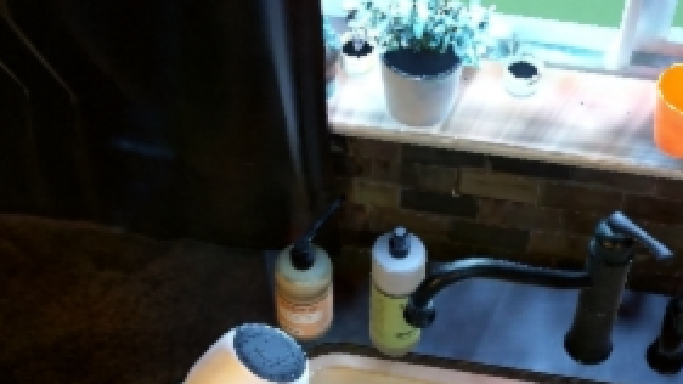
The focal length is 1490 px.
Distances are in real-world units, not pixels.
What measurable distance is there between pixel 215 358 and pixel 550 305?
65.0 cm

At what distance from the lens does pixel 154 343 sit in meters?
1.800

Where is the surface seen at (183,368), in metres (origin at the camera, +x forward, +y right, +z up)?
(1.779, -0.189, -0.211)

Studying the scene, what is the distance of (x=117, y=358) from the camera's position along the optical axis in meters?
1.787

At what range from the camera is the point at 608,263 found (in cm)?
162.7

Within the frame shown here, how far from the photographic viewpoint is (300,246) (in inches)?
66.43

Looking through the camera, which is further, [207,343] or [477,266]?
[207,343]

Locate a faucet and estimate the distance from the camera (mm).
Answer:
[582,341], 1755 mm

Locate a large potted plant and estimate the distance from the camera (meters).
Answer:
(441, 52), 1.562 meters

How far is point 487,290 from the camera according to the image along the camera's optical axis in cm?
184.7

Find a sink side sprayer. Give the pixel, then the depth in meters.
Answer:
(674,331), 1.718 meters

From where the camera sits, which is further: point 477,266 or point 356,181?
point 356,181

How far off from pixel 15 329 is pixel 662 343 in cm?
77.8

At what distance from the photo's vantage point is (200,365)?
131.8cm

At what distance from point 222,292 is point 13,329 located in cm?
25.7

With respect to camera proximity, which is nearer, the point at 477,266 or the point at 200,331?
the point at 477,266

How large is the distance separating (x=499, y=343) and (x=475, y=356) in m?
0.035

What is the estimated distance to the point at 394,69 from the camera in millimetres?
1580

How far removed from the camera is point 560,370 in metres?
1.775

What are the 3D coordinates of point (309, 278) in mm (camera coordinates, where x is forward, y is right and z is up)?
(1707, -36, -99)
